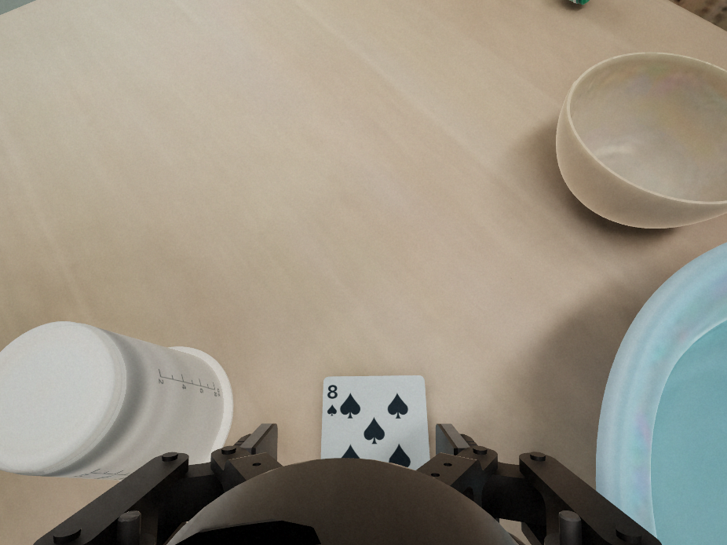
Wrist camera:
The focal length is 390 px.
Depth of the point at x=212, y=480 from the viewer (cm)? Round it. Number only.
13
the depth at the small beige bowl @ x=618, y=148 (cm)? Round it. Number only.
28
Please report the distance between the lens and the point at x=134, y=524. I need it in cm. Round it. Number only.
9
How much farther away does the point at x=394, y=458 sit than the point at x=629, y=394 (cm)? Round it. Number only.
6
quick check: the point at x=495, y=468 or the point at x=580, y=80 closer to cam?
point at x=495, y=468
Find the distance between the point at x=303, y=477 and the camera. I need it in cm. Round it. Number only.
6
